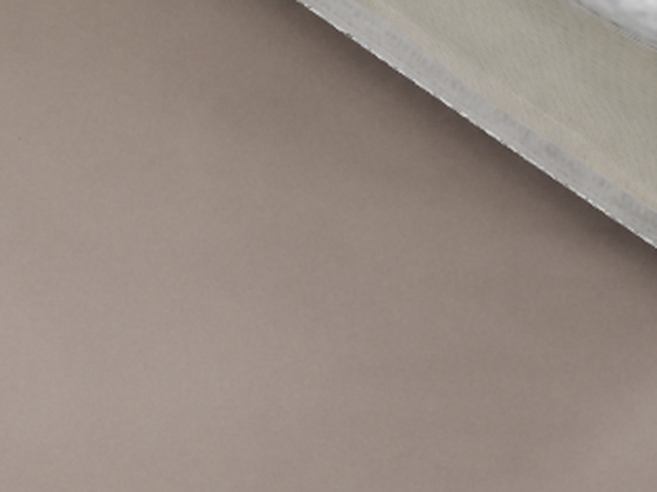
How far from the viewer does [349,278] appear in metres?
0.26

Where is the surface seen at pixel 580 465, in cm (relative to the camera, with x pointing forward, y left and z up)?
(24.5, -3.7, -3.3)

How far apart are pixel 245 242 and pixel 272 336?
16 millimetres

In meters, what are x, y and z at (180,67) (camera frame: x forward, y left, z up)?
(0.266, 0.024, 0.029)

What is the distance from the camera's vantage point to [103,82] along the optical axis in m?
0.27

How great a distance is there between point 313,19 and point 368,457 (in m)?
0.07

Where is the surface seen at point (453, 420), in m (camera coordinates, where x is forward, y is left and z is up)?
(0.250, -0.019, -0.026)

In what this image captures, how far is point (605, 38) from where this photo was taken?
0.14 meters

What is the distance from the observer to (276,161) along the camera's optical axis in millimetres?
261

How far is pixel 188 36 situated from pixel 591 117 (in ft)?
0.37

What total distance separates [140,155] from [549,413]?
3.05 inches

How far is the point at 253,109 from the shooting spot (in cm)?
26.3

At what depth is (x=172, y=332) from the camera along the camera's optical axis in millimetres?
261

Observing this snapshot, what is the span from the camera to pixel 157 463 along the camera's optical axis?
0.849 feet

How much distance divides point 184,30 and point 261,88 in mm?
17

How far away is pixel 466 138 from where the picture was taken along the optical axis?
10.03 inches

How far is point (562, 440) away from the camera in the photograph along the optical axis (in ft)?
0.81
